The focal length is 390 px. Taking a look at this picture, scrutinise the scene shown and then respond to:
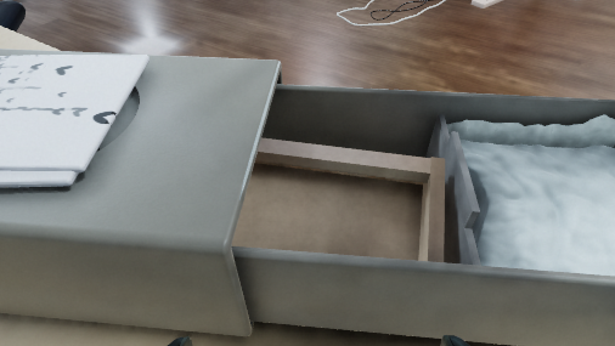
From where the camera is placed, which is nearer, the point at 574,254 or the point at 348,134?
the point at 574,254

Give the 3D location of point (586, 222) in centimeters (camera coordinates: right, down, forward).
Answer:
(11.9, 2.1, 16.6)

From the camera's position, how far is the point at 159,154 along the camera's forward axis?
0.490ft

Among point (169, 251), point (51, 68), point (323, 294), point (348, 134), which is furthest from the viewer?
point (348, 134)

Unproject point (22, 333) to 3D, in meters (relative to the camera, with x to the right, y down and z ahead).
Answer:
(-0.127, 0.071, 0.172)

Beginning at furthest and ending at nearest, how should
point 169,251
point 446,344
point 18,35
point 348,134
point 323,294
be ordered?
1. point 18,35
2. point 348,134
3. point 323,294
4. point 169,251
5. point 446,344

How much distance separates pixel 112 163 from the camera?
146 mm

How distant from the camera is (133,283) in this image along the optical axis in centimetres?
14.1

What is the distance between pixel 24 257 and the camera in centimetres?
13.5

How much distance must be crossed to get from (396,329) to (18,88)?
0.192 m

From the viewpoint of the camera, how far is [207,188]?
5.38 inches

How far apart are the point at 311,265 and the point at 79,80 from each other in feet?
0.439

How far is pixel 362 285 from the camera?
137 millimetres

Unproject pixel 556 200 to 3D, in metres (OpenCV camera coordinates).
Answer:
(0.112, 0.013, 0.176)

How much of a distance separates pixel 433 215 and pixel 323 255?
56mm

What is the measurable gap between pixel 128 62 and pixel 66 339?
12.9 centimetres

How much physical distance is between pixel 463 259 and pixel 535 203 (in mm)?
50

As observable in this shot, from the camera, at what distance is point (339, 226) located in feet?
0.594

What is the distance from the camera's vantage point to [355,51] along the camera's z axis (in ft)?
6.254

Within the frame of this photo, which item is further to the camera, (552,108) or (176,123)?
(552,108)

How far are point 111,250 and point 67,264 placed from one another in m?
0.023

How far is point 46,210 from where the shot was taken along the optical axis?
130mm

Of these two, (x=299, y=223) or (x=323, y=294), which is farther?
(x=299, y=223)
